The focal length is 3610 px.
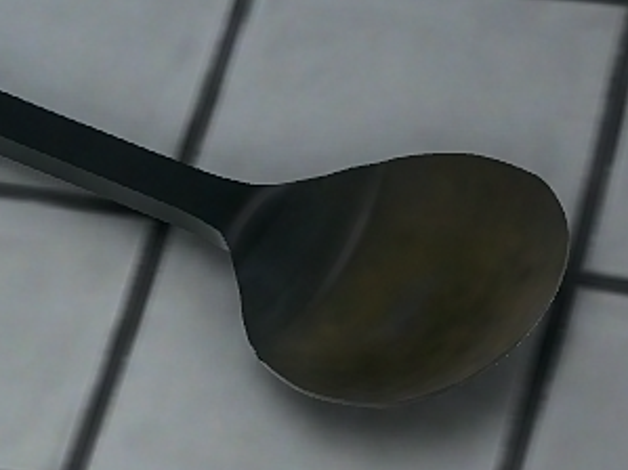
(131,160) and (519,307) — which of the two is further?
(131,160)

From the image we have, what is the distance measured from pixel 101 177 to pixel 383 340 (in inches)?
1.53

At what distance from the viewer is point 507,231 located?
1.287 ft

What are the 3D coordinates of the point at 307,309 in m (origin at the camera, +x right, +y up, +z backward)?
(-0.001, -0.008, -0.399)

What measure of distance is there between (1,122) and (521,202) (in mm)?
64

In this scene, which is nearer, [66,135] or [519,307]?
[519,307]

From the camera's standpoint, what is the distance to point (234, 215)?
400mm

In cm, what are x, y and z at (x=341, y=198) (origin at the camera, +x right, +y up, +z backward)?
(0.3, 0.4, -40.3)

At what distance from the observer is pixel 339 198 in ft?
1.321

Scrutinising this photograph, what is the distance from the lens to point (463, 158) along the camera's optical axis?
0.397m

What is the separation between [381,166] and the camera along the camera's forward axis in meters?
0.402

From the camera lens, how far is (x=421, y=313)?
39.5cm

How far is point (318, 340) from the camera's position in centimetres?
39.5

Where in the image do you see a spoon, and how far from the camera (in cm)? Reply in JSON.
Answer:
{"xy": [419, 309], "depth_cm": 39.5}

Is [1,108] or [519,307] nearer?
[519,307]

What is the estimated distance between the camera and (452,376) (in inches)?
14.92
